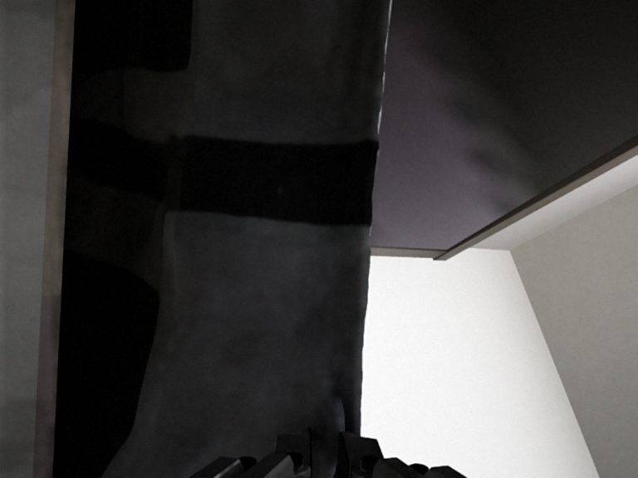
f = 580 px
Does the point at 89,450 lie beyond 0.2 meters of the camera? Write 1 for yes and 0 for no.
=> 1
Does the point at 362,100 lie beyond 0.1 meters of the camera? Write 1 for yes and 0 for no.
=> 1
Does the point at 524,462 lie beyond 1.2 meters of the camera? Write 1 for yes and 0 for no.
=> 1
